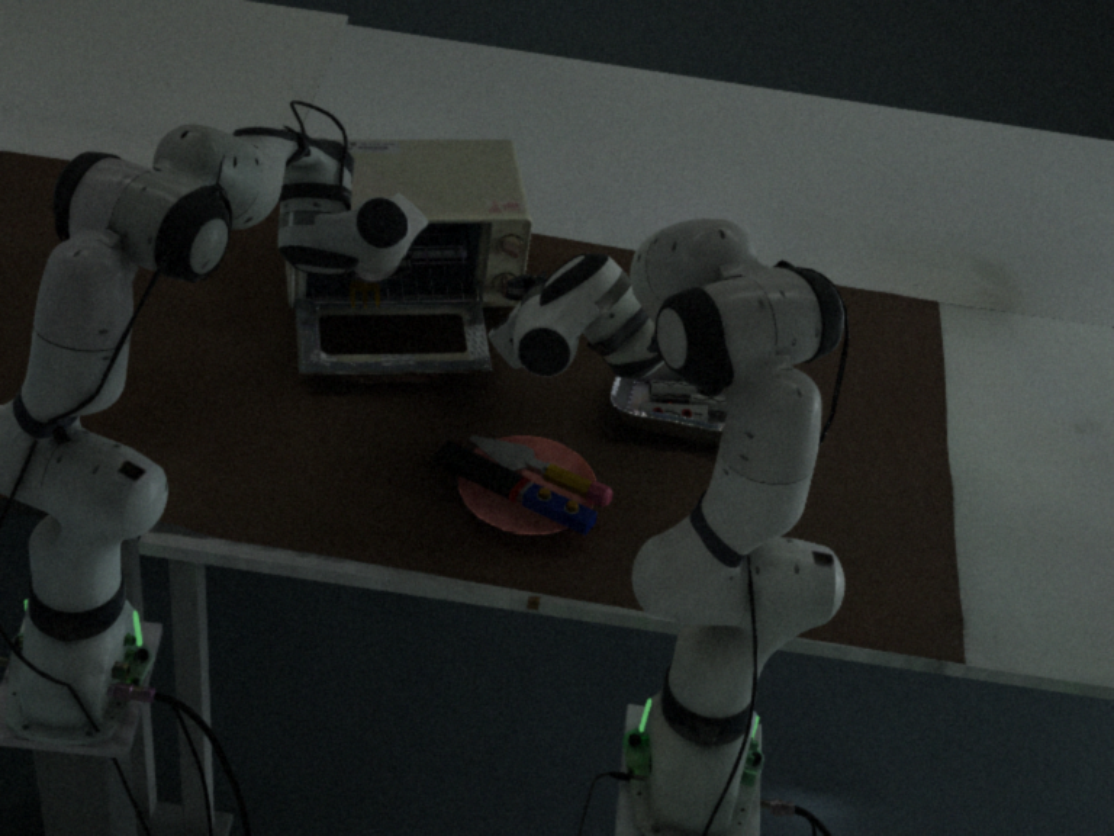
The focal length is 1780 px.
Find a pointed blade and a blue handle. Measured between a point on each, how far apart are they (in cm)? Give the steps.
Pointed blade: pixel (512, 452), depth ≈ 254.3 cm
Blue handle: pixel (556, 508), depth ≈ 244.5 cm
Gap in the image plane ≈ 9.8 cm
Depth gap = 254.3 − 244.5 = 9.8 cm
Total distance = √(gap in the image plane² + depth gap²) = √(9.8² + 9.8²) = 13.9 cm
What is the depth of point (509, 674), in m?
3.252
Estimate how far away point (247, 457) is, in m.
2.525
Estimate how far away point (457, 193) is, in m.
2.701
